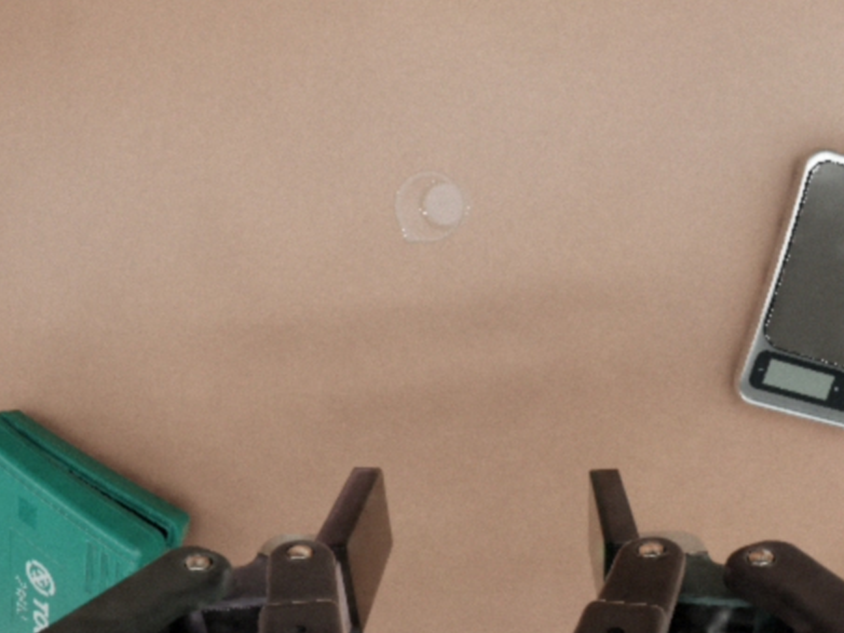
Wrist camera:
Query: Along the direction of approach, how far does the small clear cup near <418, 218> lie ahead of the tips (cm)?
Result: 36.0cm
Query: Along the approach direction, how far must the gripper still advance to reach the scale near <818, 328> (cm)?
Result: 32.5cm
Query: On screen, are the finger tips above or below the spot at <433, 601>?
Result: above
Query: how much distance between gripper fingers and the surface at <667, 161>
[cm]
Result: 39.3cm
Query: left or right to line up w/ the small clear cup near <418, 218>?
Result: left
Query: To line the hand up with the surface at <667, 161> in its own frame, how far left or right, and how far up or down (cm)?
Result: right: 11.9cm and up: 9.7cm
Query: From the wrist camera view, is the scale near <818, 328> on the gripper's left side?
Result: no
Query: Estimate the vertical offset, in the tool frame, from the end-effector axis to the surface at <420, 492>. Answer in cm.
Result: down: 17.7cm
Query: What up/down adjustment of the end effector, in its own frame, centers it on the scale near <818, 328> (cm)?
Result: down: 2.6cm
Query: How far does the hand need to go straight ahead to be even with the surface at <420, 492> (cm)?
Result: 37.9cm
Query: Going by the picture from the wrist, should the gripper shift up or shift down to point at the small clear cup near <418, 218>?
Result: up
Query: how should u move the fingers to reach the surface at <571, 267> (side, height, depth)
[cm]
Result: right: 4.7cm, up: 1.6cm and forward: 36.8cm
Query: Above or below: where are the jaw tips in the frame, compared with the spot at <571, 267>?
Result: below
